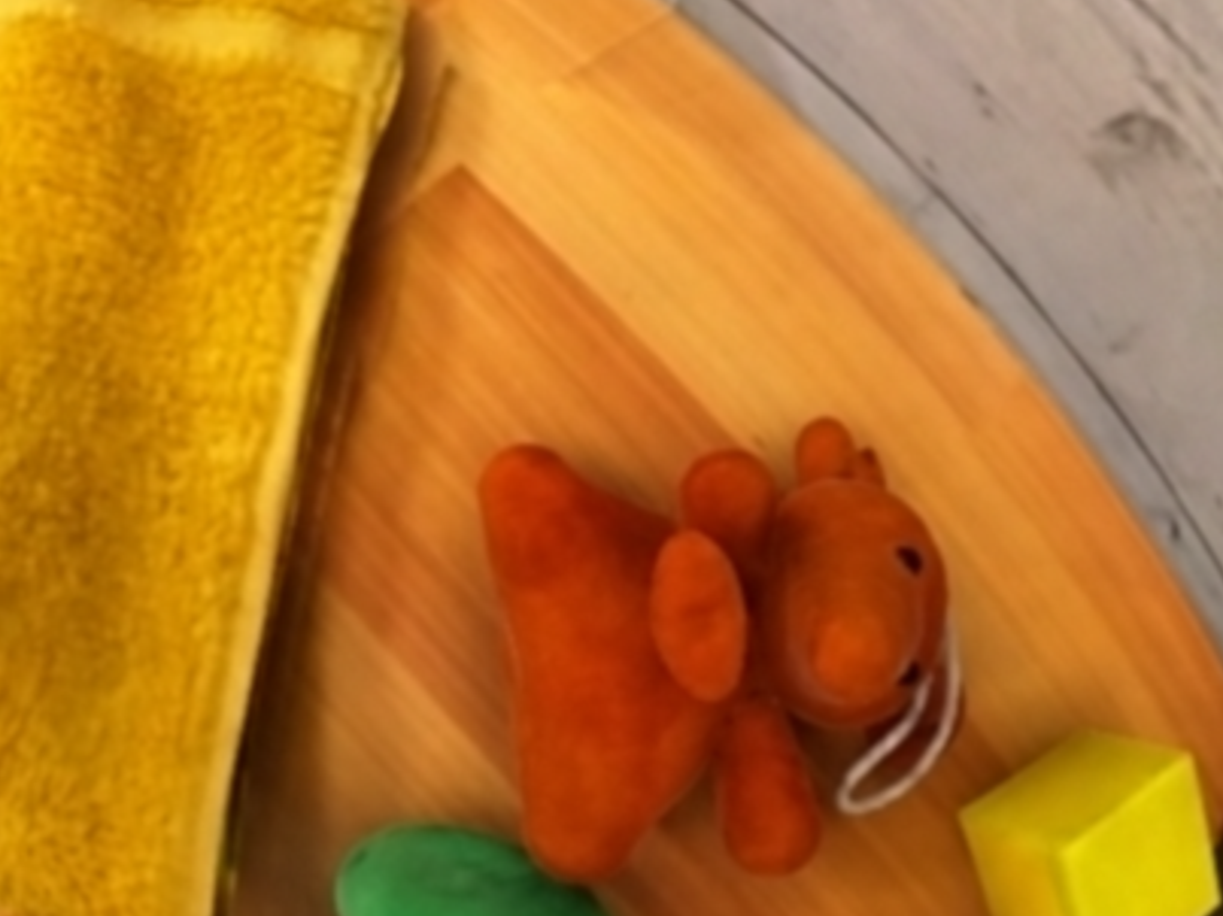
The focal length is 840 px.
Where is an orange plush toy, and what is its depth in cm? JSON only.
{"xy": [775, 586], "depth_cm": 9.8}
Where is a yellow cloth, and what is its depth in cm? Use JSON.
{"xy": [116, 189], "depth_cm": 10.6}
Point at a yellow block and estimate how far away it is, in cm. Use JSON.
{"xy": [1118, 887], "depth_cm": 9.2}
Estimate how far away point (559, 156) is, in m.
0.129
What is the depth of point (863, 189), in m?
0.129
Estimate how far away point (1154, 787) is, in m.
0.093
